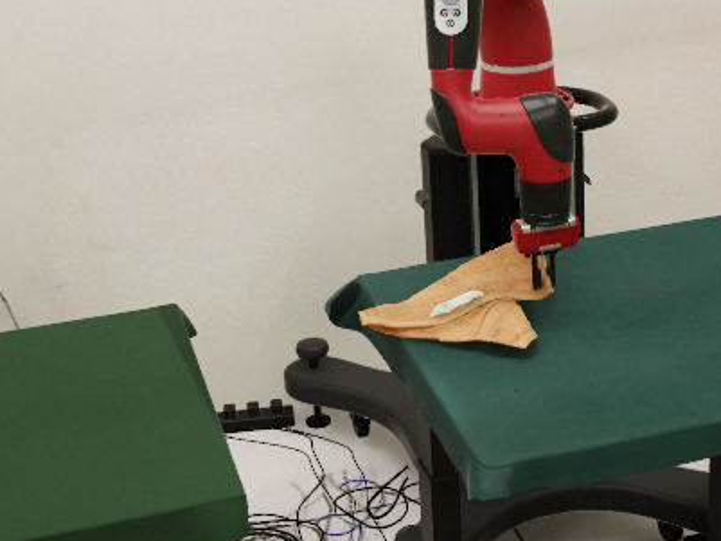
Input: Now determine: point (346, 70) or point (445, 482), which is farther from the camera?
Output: point (346, 70)
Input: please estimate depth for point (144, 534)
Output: roughly 1.92m
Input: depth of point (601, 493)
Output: roughly 2.98m
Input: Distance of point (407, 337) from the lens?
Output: roughly 2.31m
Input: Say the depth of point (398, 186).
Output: roughly 3.56m
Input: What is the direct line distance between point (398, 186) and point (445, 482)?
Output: roughly 1.14m
